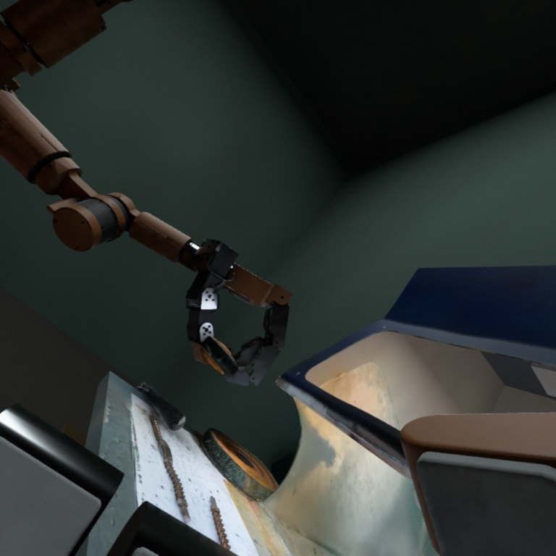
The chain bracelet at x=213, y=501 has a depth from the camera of 310 millimeters.
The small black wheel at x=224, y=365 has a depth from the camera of 414 millimeters.
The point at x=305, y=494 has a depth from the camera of 439 millimeters.
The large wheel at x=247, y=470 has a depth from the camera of 435 millimeters.
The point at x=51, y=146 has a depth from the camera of 452 millimeters.
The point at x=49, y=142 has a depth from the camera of 453 millimeters.
